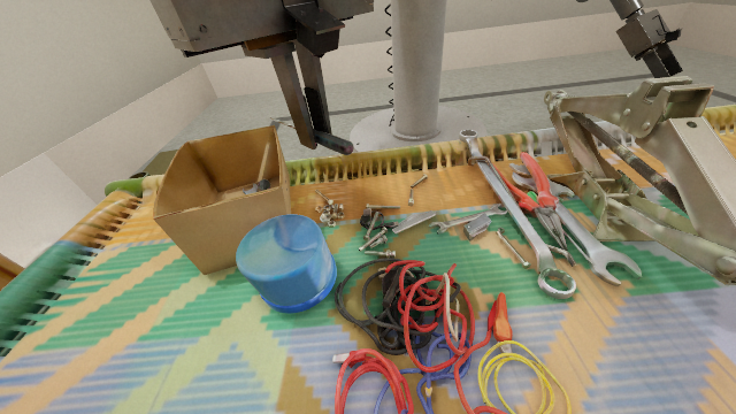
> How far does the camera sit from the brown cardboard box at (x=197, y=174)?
~42.3 cm
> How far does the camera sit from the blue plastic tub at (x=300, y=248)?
~27.6 cm
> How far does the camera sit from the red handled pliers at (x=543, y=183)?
~39.5 cm
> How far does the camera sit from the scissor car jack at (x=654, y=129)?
~28.2 cm
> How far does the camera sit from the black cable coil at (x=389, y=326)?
~24.9 cm
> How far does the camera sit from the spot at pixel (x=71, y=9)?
~130.5 cm
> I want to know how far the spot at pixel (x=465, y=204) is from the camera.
~41.6 cm
